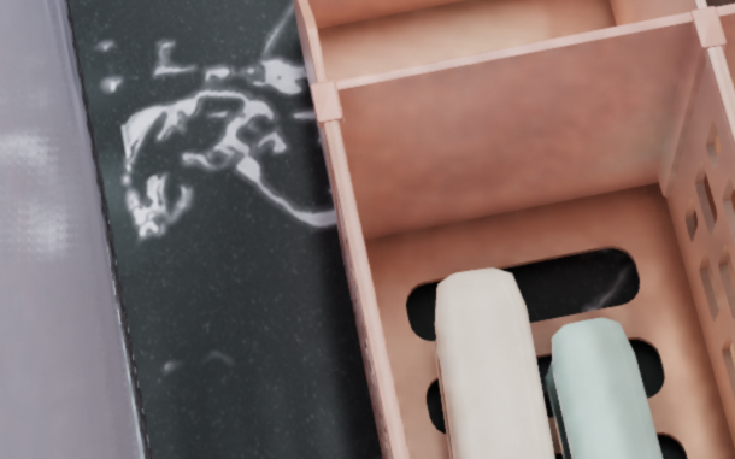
For the log: distance between the pale green stapler at (591,393) and the large cream stapler at (488,448)? Give it in m.
0.031 m
i need the depth for the pale green stapler at (591,393)
Give it in m.
0.443 m
Depth of the large cream stapler at (488,448) from the viewer? Give it in m.
0.426 m
Depth reading at the surface at (505,382)? Give it in m.
0.431 m
What's the length of the vector from the surface at (727,323) to the surface at (118,66)? Give it in m.
0.174 m
